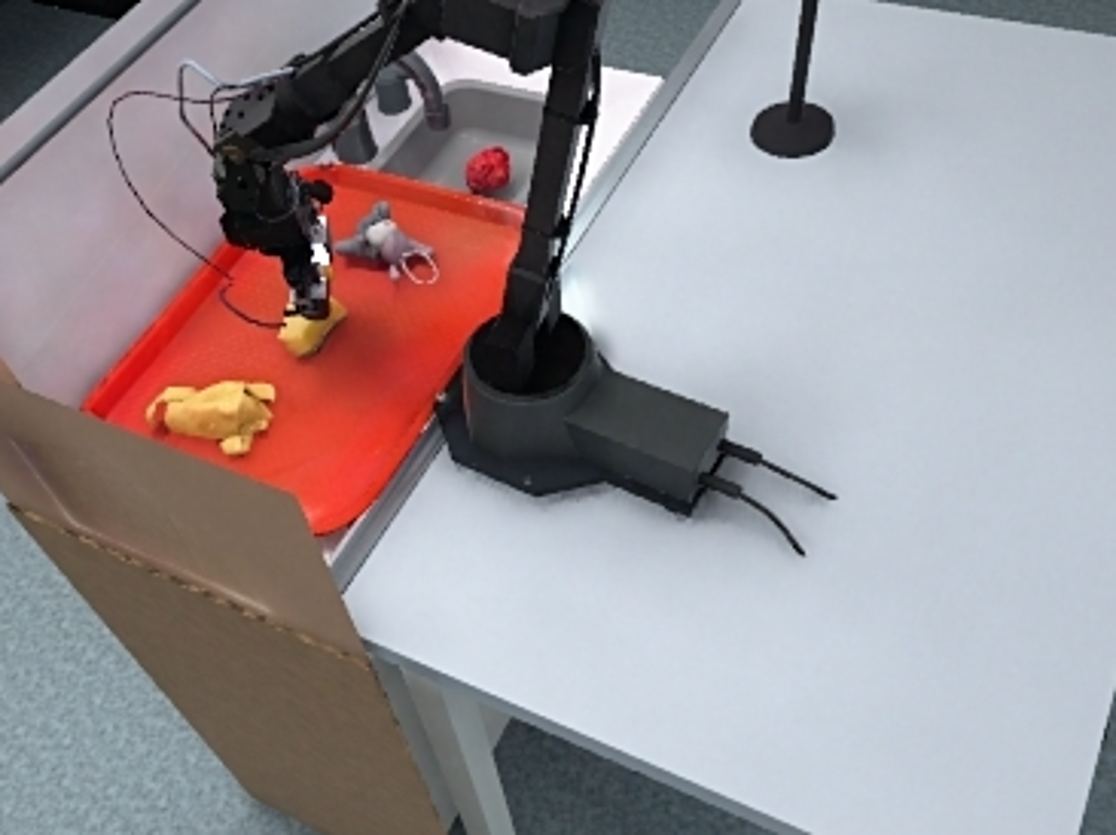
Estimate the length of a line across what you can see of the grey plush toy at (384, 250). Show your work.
Real size ≈ 8.2 cm
Endpoints: (356, 222), (417, 283)
Size in pixels = √((417 - 356)² + (283 - 222)²) = 86 px
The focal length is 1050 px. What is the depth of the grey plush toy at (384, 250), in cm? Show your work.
Depth = focal length · real size / size in pixels = 1050 · 8.2 / 86 = 100.1 cm
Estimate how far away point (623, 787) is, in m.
1.463
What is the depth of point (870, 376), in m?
0.846
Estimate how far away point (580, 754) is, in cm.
149.8
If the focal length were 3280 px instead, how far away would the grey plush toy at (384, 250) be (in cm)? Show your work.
Depth = focal length · real size / size in pixels = 3280 · 8.2 / 86 = 312.7 cm
